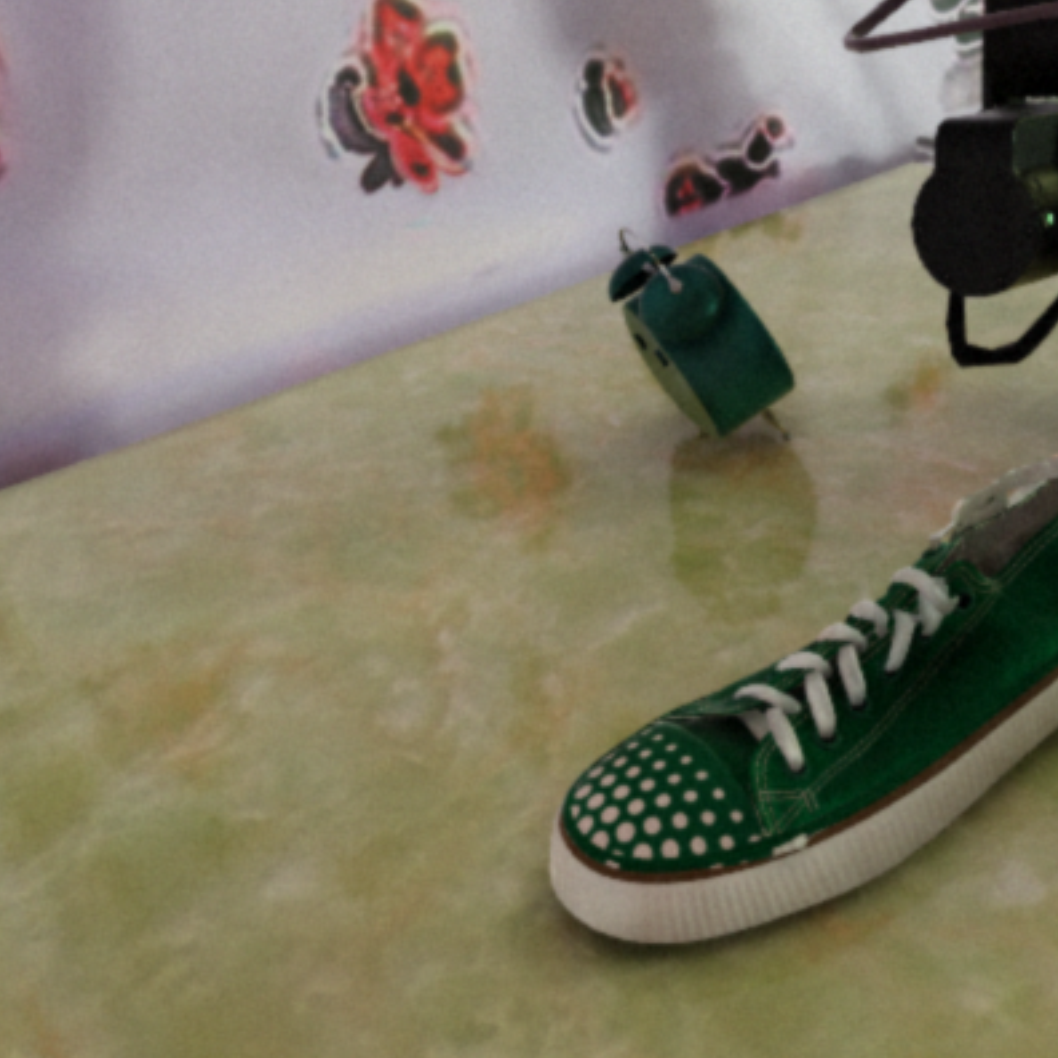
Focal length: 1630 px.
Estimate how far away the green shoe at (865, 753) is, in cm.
52.7
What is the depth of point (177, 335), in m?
1.00
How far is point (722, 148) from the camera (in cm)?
113.3
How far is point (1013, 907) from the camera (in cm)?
48.7
